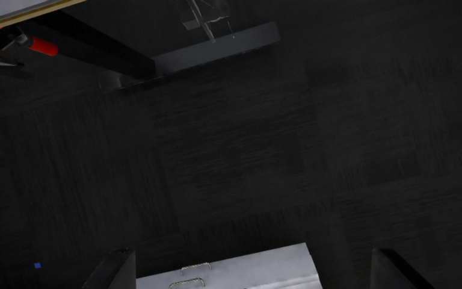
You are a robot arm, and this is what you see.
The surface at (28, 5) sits 16.0 in from the camera.
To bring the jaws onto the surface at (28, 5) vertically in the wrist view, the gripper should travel 6.7 in up.
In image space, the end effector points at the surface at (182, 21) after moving up.
